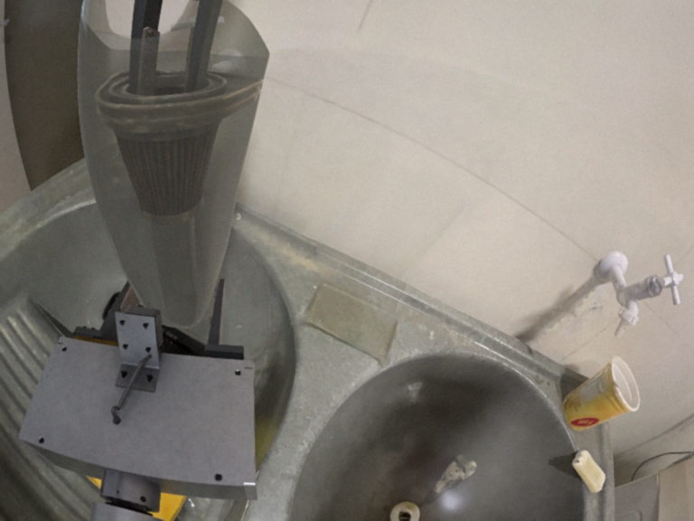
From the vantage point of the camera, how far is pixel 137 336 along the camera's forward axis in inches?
6.02

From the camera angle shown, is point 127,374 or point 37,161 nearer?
point 127,374

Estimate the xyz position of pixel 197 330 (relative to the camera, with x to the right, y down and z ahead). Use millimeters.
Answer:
(-260, 122, 490)

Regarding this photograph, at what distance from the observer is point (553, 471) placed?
0.37m

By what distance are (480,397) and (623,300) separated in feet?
0.95

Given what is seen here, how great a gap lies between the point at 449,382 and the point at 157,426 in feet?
1.47

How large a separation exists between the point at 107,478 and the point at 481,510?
1.929 feet

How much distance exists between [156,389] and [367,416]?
1.169ft

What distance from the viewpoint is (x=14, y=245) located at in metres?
0.27

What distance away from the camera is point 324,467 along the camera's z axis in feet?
1.23

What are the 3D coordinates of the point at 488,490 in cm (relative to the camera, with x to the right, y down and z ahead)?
(26.1, 42.4, 42.3)

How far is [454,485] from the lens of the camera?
0.45m

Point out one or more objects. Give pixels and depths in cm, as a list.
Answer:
- cream soap bar [587, 475]: 30.4 cm
- white wall tap [614, 268]: 32.6 cm
- smoky vacuum dust cup [158, 194]: 14.1 cm

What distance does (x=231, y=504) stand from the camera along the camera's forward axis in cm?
24.6

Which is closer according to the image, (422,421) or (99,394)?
(99,394)

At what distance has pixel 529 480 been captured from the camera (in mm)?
393

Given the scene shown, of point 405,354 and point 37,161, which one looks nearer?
point 405,354

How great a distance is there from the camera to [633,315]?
26.2 centimetres
